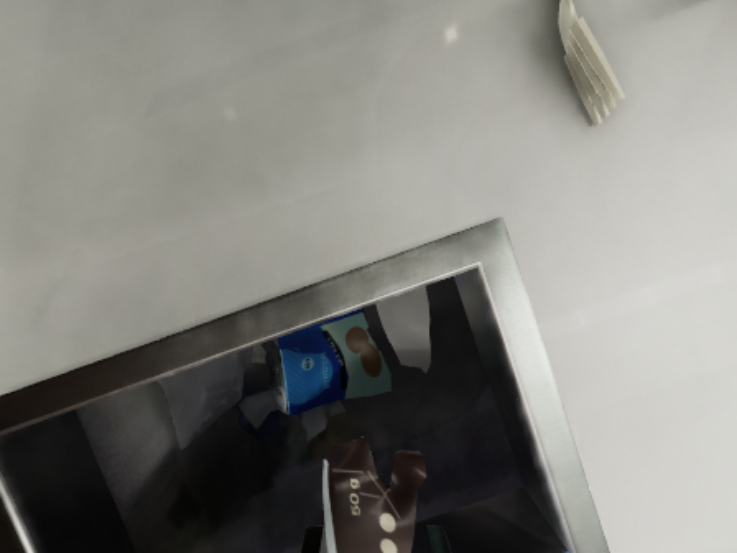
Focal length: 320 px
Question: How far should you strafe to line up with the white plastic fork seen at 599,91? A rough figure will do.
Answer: Right by 0.09 meters.

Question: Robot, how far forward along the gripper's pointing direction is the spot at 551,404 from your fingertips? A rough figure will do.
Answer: 0.04 meters.

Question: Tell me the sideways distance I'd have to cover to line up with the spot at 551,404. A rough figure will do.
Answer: Right by 0.09 meters.

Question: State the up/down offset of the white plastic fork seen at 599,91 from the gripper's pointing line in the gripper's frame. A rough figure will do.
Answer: Up by 0.17 meters.

